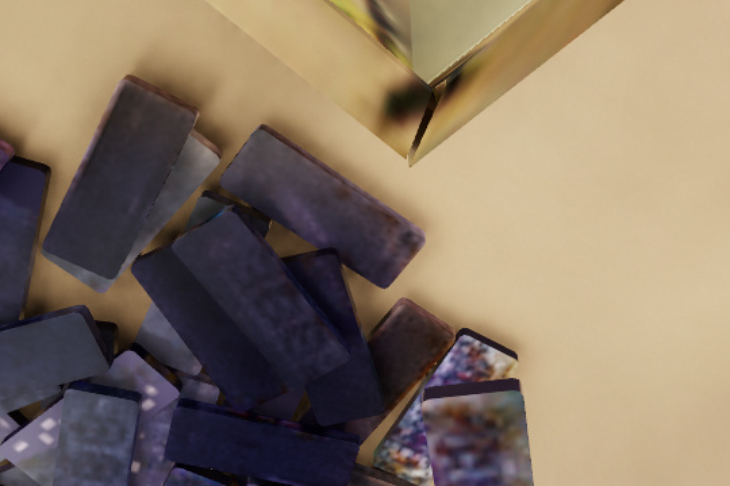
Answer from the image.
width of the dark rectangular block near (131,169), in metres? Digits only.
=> 0.010
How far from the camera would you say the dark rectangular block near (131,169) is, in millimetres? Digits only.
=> 121
